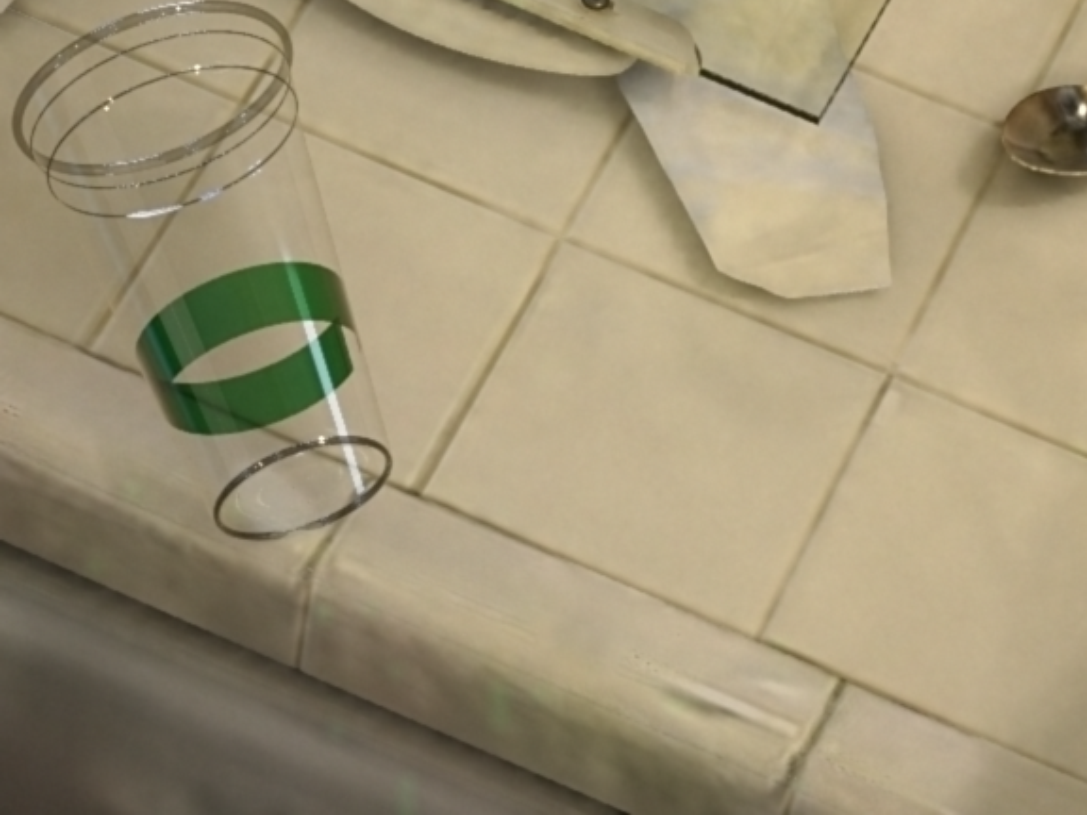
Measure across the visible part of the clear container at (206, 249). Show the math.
Physical size ≈ 16.2 cm
Edge pixels: (134, 13), (262, 541)
Size in the image = sqrt((262 - 134)^2 + (541 - 13)^2) = 543 px
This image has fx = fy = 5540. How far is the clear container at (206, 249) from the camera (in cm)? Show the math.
Distance = focal length * physical size / size in the image = 5540 * 16.2 / 543 = 165.3 cm
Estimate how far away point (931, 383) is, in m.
1.72
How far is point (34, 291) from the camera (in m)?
1.69
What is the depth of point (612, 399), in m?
1.70
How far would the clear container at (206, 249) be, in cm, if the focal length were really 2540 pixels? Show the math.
Distance = focal length * physical size / size in the image = 2540 * 16.2 / 543 = 75.8 cm
